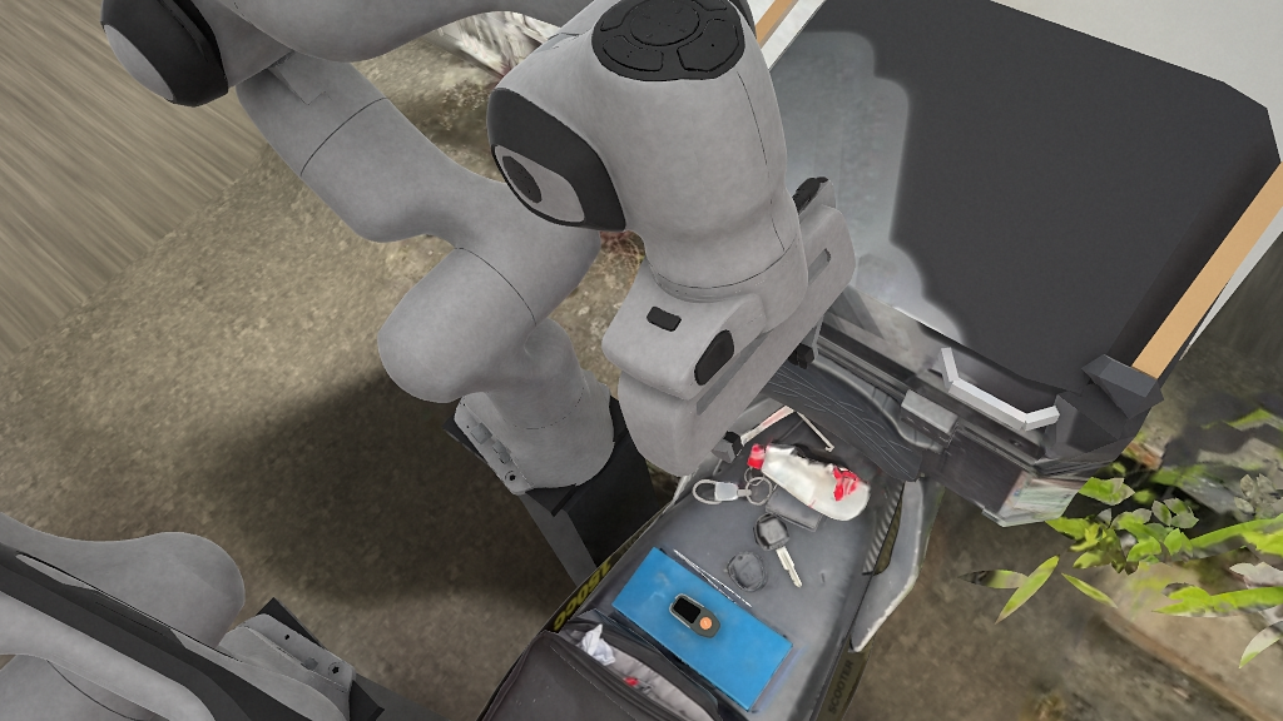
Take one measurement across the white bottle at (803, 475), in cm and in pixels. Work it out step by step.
Real size ≈ 12.2 cm
Endpoints: (765, 456), (865, 506)
Apparent size = √((865 − 765)² + (506 − 456)²) = 112 px
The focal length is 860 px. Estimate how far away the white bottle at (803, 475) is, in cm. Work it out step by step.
Distance = focal length × real size / apparent size = 860 × 12.2 / 112 = 93.7 cm
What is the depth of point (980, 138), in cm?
67.7
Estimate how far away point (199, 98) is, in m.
0.678
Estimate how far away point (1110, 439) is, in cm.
59.2
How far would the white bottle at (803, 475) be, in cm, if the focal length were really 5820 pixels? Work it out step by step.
Distance = focal length × real size / apparent size = 5820 × 12.2 / 112 = 634.0 cm
